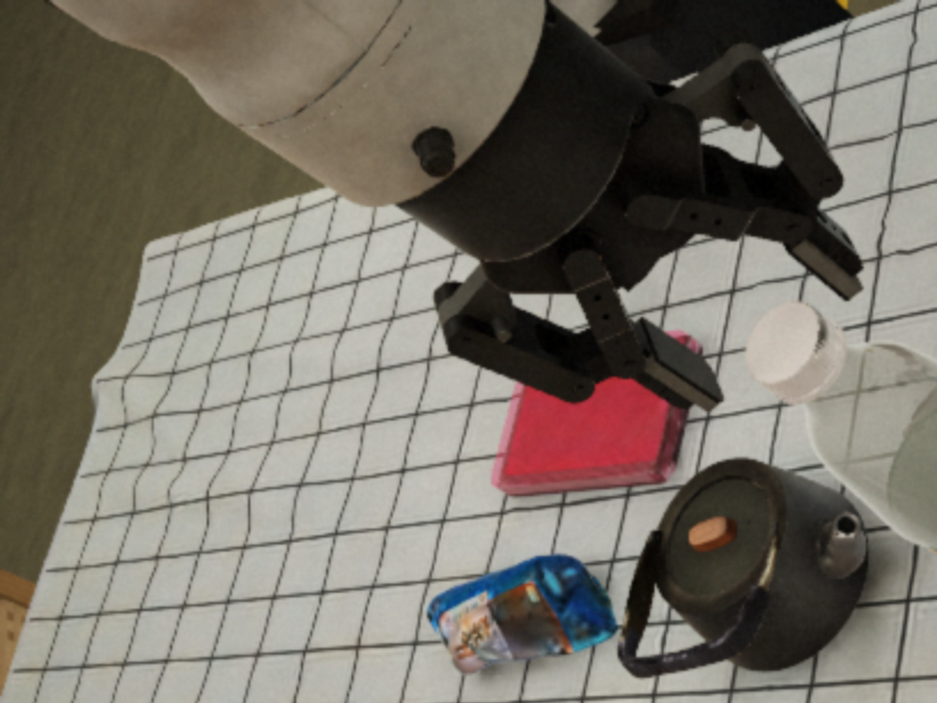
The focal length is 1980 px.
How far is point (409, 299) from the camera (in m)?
1.268
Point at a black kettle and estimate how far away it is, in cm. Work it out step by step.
Location: (772, 600)
Edges: (643, 551), (849, 619)
Size in the image = √((849 − 643)² + (619 − 551)²) = 217 px
Actual size ≈ 10.1 cm
Depth = focal length × actual size / size in the image = 1980 × 10.1 / 217 = 92.2 cm
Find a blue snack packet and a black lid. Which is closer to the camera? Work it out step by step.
Blue snack packet: at (543, 626), depth ≈ 102.0 cm
Black lid: at (726, 522), depth ≈ 91.1 cm
Compare the depths: 91.1 < 102.0
Closer: black lid
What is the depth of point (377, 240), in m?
1.323
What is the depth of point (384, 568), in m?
1.169
